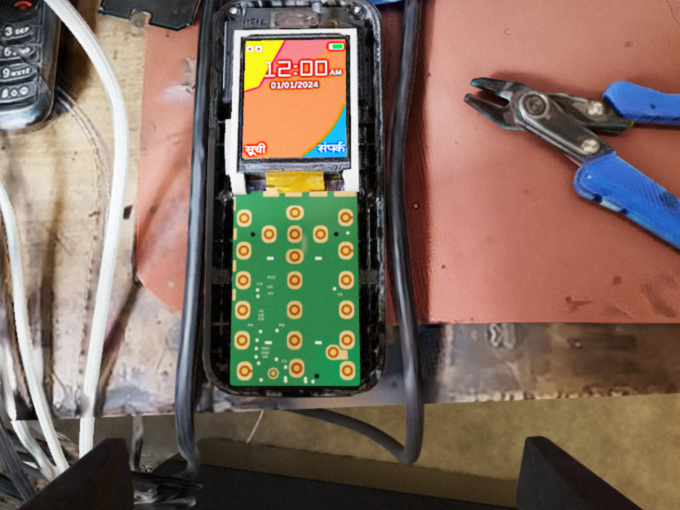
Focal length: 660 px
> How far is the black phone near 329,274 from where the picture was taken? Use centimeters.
Roughly 17.8 centimeters.
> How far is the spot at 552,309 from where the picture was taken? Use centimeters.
Roughly 19.0 centimeters.
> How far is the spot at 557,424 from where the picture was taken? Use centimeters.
Roughly 99.3 centimeters.
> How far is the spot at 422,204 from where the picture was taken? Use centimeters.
Roughly 19.4 centimeters.
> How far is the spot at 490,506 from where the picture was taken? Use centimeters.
Roughly 73.2 centimeters.
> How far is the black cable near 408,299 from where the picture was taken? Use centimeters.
Roughly 18.5 centimeters.
